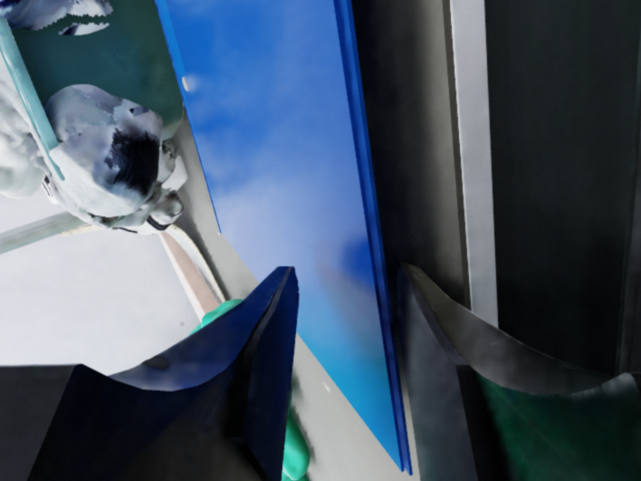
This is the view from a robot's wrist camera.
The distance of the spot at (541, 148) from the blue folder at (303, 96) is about 2 in.
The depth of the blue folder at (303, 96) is 5 in.
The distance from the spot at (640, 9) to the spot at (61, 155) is 12 in.
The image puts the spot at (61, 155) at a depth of 11 in.
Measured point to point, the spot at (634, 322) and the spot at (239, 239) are 9 in apart.
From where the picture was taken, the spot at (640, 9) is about 3 in away.
